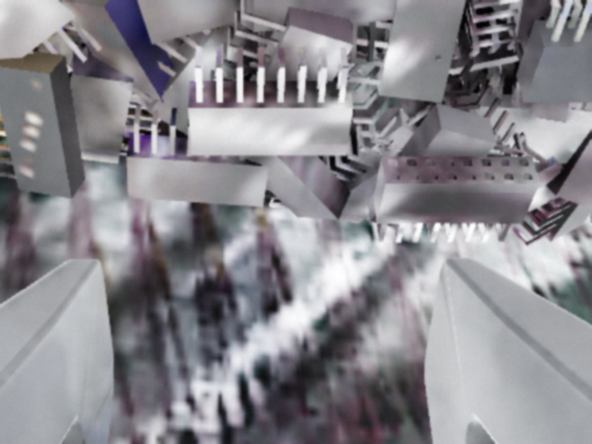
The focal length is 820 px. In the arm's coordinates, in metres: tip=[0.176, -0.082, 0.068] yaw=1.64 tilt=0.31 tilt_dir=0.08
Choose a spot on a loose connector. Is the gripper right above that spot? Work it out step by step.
Loose connector: at (219, 114)
Where the gripper would land: (263, 38)
Error right in the image ≈ -0.005 m
Error up in the image ≈ -0.007 m
Image right, in the arm's axes = (cos(yaw), sin(yaw)) = (cos(1.64), sin(1.64)) = (-0.069, 0.998)
Image up, in the arm's axes = (-sin(yaw), cos(yaw)) = (-0.998, -0.069)
Move = error right × image right + error up × image up = -0.005 × (-0.069, 0.998) + (-0.007) × (-0.998, -0.069) = (0.007, -0.005) m
New position = tip + move = (0.176, -0.082) + (0.007, -0.005) = (0.183, -0.087) m
Distance to move = √(0.007² + (-0.005)²) = 0.009 m
Lined up (within 0.02 m)? 0.009 < 0.02, so yes
